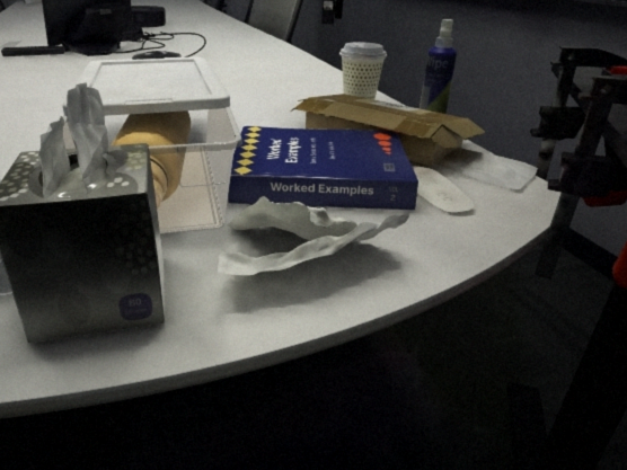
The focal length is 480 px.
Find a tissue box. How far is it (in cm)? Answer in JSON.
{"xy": [91, 254], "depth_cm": 37.8}
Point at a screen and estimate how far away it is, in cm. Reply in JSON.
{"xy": [90, 18], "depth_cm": 147.6}
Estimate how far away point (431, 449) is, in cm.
111.3
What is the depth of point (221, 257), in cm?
45.7
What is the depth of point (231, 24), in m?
2.19
